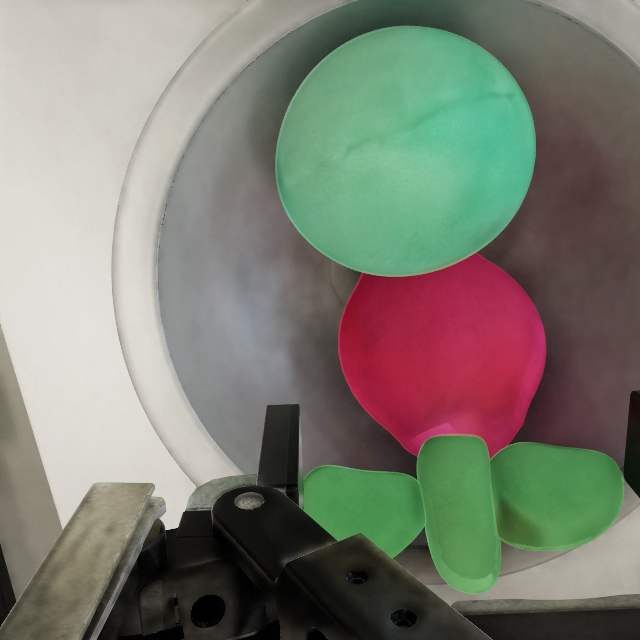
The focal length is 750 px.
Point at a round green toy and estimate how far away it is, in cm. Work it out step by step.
Position in the image: (406, 124)
Opposite edges: (348, 267), (463, 37)
Apparent span = sqrt((463 - 348)**2 + (267 - 37)**2) = 257 px
Physical span ~ 6.3 cm
Depth = focal length * physical span / apparent span = 750 * 6.3 / 257 = 18.4 cm
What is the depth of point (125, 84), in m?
0.182
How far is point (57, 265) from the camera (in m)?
0.188
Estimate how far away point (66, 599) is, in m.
0.088
